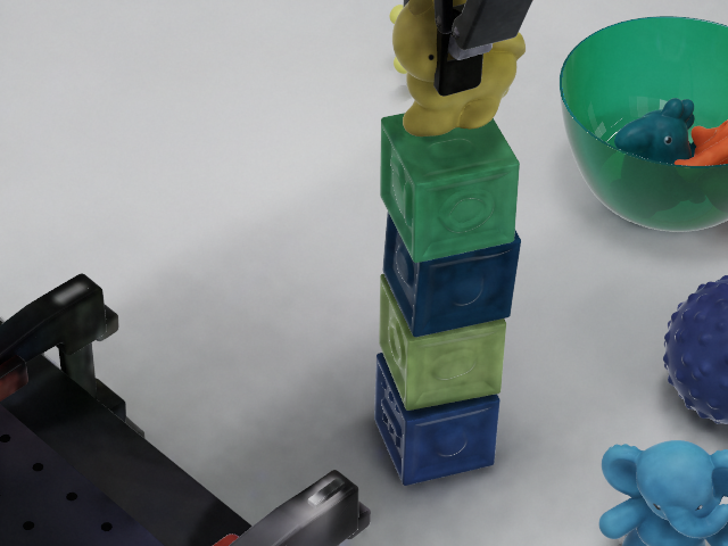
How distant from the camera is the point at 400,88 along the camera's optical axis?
138.6cm

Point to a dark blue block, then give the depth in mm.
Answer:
(418, 291), 1036 mm

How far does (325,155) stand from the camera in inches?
52.49

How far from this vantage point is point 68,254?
4.133 feet

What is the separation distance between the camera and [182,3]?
57.23 inches

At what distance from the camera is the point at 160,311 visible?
4.016 ft

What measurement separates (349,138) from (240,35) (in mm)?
135

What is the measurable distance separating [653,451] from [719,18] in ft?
1.669

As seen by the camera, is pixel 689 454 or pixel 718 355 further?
pixel 718 355

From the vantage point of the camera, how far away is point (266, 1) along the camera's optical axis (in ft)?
4.781

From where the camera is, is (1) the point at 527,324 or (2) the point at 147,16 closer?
(1) the point at 527,324

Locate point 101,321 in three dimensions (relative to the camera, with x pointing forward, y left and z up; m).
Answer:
(1.026, 0.132, -0.024)

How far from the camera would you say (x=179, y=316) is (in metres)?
1.221

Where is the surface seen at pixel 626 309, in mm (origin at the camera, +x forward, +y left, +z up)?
(1231, -158, -22)

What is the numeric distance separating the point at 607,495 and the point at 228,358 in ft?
0.777

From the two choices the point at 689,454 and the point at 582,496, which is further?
the point at 582,496

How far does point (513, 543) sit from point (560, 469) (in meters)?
0.061

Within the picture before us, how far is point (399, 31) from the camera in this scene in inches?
36.94
